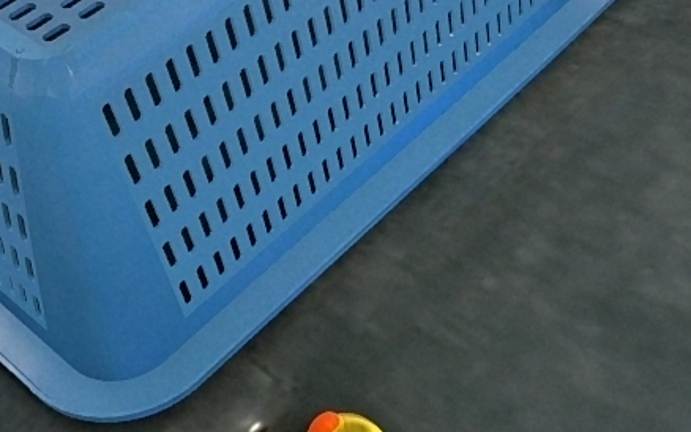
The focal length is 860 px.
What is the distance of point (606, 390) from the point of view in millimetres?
269

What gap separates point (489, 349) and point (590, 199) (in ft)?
0.251

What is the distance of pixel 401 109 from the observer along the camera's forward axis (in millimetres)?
325

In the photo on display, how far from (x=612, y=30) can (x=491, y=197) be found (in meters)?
0.113

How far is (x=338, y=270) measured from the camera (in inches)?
11.83

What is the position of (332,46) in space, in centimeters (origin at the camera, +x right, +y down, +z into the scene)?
(-0.5, -5.5, 28.3)

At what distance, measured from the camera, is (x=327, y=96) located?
0.290 metres

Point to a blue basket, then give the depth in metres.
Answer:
(126,298), 0.252 metres

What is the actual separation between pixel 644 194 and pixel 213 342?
164 mm

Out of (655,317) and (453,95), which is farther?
(453,95)

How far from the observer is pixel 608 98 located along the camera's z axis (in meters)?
0.355

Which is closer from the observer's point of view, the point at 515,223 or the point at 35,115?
the point at 35,115

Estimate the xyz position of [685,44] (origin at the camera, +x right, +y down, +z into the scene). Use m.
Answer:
(0.141, -0.071, 0.376)

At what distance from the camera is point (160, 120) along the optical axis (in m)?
0.237

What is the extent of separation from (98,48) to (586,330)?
0.175 meters

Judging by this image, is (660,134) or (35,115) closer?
(35,115)

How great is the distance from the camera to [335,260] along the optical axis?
303 mm

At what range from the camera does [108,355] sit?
0.262m
